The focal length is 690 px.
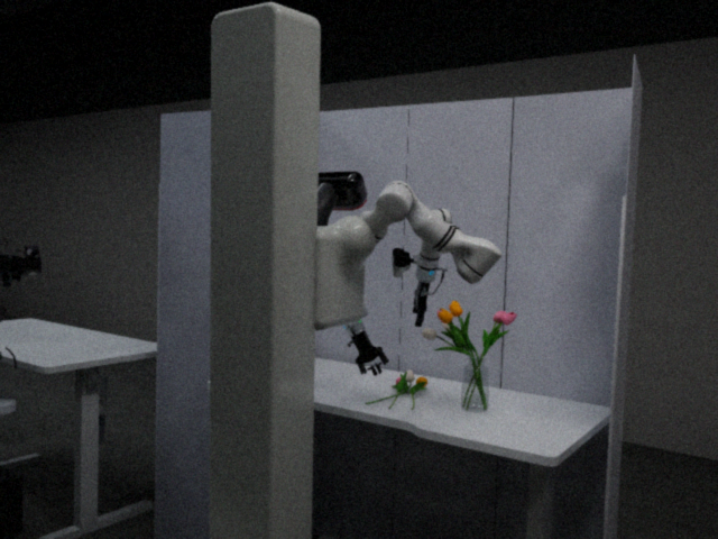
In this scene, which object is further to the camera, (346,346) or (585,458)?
(346,346)

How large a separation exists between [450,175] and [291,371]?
3.774ft

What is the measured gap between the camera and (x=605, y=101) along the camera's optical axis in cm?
216.7

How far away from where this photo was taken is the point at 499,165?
7.783 feet

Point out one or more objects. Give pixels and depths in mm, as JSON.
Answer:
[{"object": "clear glass vase", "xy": [479, 389], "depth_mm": 2036}]

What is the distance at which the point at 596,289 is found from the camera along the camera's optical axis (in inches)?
86.54

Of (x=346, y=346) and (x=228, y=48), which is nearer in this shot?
(x=228, y=48)

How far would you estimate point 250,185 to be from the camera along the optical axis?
155.8cm

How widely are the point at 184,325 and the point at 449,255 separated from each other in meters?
1.039

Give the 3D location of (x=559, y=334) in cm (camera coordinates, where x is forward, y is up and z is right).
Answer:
(227.0, -21.3, 66.3)

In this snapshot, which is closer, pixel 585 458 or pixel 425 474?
pixel 585 458

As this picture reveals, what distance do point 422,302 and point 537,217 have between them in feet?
1.889

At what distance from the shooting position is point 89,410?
2.765 meters

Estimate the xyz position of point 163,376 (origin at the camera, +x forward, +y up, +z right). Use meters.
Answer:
(2.691, -0.420, -0.768)

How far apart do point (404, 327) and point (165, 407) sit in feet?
3.246

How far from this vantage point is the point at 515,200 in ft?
7.694

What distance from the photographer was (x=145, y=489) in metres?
3.277

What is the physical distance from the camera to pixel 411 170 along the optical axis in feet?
8.381
